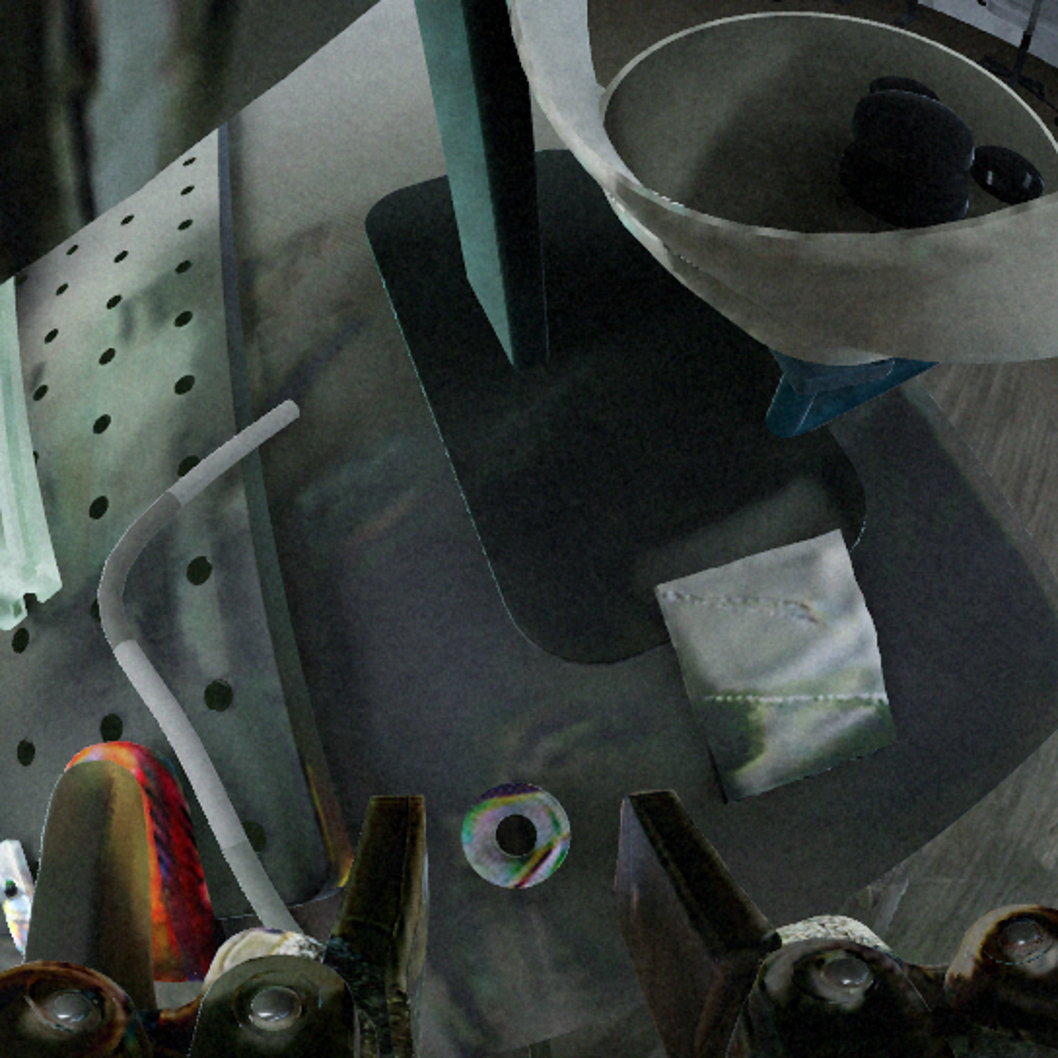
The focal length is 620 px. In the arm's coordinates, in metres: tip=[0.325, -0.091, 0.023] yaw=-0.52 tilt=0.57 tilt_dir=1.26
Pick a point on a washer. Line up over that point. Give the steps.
Washer: pixel (512, 866)
Where the gripper would land: (534, 844)
Gap right in the image ~ -0.004 m
Gap up in the image ~ -0.003 m
Image right, in the arm's axes = (cos(yaw), sin(yaw)) = (cos(-0.52), sin(-0.52)) = (0.868, -0.497)
Image up, in the arm's axes = (-sin(yaw), cos(yaw)) = (0.497, 0.868)
Move = gap right * image right + gap up * image up = -0.004 * (0.868, -0.497) + (-0.003) * (0.497, 0.868) = (-0.005, -0.001) m
Target = tip + move = (0.325, -0.091) + (-0.005, -0.001) = (0.320, -0.092) m
Distance to move = sqrt((-0.005)**2 + (-0.001)**2) = 0.005 m
Lined up before moving (within 0.02 m)? 0.005 < 0.02, so yes
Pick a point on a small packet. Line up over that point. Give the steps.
Small packet: pixel (819, 670)
Where the gripper would land: (534, 844)
Gap right in the image ~ 0.053 m
Gap up in the image ~ 0.027 m
Image right, in the arm's axes = (cos(yaw), sin(yaw)) = (cos(-0.52), sin(-0.52)) = (0.868, -0.497)
Image up, in the arm's axes = (-sin(yaw), cos(yaw)) = (0.497, 0.868)
Move = gap right * image right + gap up * image up = 0.053 * (0.868, -0.497) + 0.027 * (0.497, 0.868) = (0.059, -0.003) m
Target = tip + move = (0.325, -0.091) + (0.059, -0.003) = (0.384, -0.094) m
Distance to move = sqrt(0.059**2 + (-0.003)**2) = 0.059 m
Lined up before moving (within 0.02 m)? 0.059 >= 0.02, so no
